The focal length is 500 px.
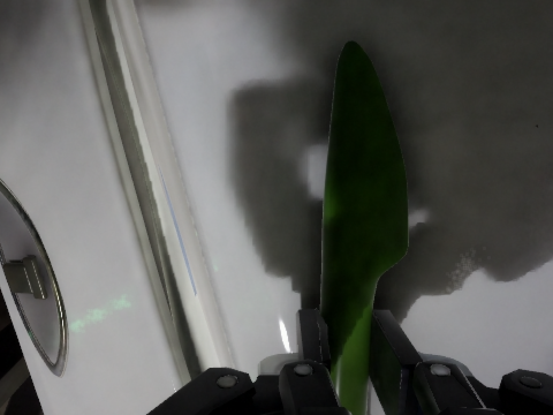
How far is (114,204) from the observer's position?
18.7 cm

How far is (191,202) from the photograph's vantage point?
173mm

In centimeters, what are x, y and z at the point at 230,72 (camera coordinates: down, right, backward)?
(-4.2, -1.4, -15.7)

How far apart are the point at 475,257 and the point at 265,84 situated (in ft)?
0.295

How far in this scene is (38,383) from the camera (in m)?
0.253

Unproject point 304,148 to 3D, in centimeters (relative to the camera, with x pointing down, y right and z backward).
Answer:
(-1.9, 0.9, -16.2)

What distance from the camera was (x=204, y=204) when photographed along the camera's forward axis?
170 mm

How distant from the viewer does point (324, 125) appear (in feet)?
0.528

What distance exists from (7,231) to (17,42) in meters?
0.087

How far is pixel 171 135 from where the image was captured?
0.170 metres

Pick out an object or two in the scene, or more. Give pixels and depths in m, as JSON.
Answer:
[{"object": "green plastic utensil", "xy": [370, 233], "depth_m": 0.149}]

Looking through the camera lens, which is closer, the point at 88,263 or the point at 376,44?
the point at 376,44

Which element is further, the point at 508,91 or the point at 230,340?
the point at 230,340

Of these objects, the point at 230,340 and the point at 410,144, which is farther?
the point at 230,340

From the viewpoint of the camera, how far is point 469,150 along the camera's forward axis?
0.536ft

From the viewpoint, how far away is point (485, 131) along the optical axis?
16.2cm

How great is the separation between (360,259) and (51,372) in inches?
6.93

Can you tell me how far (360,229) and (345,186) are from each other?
14mm
